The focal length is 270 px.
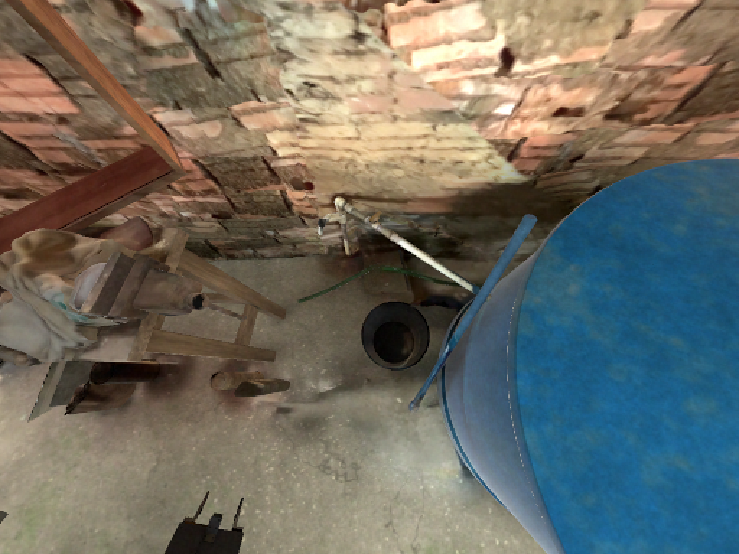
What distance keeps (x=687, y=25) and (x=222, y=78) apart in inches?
37.09

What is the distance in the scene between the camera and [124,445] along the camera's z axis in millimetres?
1105

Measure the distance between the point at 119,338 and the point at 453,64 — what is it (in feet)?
2.858

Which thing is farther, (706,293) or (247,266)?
(247,266)

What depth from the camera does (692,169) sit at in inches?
20.50

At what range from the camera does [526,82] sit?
23.91 inches

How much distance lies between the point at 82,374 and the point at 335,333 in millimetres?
1038

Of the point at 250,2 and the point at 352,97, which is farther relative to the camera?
the point at 352,97

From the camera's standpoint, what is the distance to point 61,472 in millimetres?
1085

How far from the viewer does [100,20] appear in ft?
1.582

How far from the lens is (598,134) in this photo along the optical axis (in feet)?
2.446

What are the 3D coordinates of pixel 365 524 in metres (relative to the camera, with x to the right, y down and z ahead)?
(-0.013, 0.902, 0.966)

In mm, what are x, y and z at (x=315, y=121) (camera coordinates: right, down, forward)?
(-139, -398, 680)

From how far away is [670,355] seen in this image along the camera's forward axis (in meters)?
0.378

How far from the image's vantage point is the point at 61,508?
1042mm

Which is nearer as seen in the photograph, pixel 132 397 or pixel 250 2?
pixel 250 2

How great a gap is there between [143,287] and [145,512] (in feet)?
3.876
